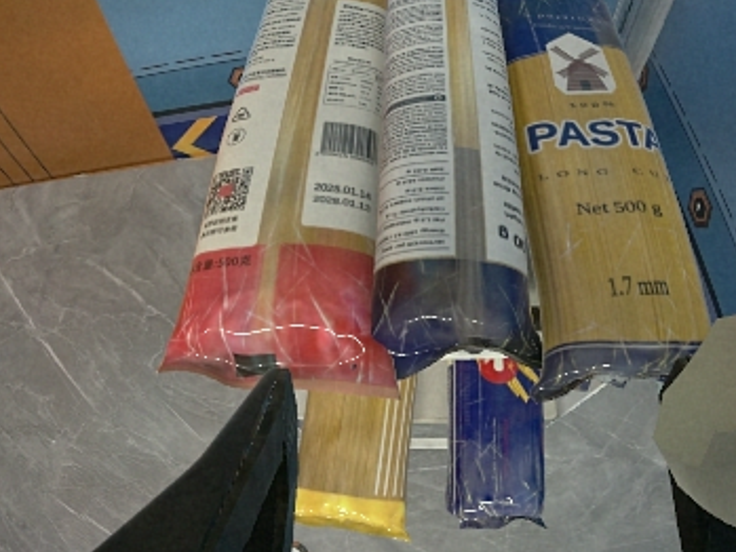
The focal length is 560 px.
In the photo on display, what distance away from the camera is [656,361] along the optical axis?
0.593ft

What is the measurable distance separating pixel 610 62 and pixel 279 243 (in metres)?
0.198

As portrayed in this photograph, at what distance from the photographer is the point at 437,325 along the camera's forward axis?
0.188m

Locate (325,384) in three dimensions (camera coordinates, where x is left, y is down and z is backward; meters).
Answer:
(0.015, 0.039, -0.200)

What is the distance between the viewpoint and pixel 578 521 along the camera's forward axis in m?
0.505

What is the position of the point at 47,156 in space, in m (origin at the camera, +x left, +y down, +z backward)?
(0.455, -0.155, -0.693)

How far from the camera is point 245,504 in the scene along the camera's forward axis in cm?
7.1

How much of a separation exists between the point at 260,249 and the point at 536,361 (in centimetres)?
11.0

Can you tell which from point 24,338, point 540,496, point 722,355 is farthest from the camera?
point 24,338

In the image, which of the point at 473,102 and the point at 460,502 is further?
the point at 460,502

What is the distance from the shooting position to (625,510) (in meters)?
0.504

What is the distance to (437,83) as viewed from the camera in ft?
0.801

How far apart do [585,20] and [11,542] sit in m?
0.741

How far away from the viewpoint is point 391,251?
0.206m

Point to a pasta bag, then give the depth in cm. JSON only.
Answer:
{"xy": [300, 192], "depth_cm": 22.2}

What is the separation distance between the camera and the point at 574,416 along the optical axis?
0.550 meters

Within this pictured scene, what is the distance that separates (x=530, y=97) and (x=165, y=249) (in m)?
0.519

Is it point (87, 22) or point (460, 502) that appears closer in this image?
point (460, 502)
